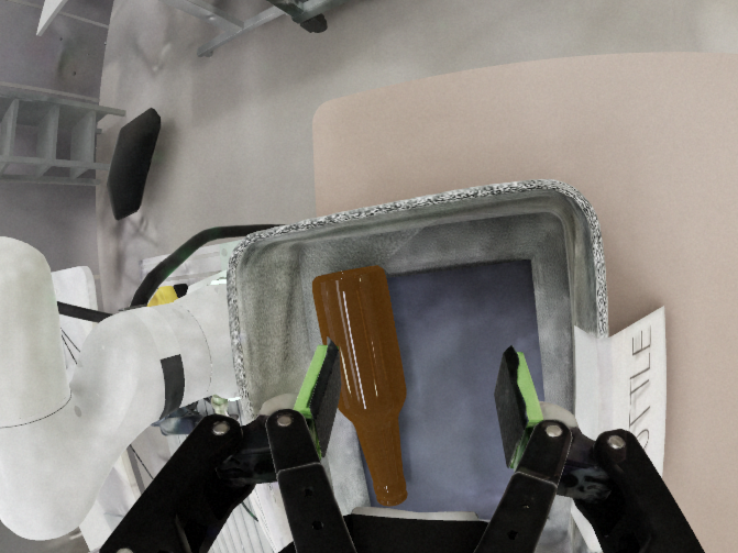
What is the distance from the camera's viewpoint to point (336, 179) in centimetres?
32.8

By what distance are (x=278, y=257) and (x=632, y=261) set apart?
25.3 centimetres

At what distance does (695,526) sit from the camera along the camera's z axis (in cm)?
20.9

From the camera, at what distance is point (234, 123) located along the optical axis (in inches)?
60.88

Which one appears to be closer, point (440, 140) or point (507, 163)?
point (507, 163)

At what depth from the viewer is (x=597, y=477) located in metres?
0.091

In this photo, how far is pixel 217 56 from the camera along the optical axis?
5.189 feet

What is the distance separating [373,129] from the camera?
1.013 feet

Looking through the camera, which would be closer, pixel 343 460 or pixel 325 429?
pixel 325 429

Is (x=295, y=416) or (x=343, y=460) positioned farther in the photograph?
(x=343, y=460)

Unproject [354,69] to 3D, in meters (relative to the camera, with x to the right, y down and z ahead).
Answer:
(-0.054, -0.715, 1.281)

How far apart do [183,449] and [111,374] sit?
0.859ft

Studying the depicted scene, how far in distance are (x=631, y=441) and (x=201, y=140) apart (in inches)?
73.94

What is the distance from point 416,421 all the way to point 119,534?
26.5cm

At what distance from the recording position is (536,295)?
0.845ft

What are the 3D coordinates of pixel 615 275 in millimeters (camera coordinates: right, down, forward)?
(165, 0, 238)

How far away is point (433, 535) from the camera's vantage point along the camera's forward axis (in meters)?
0.078
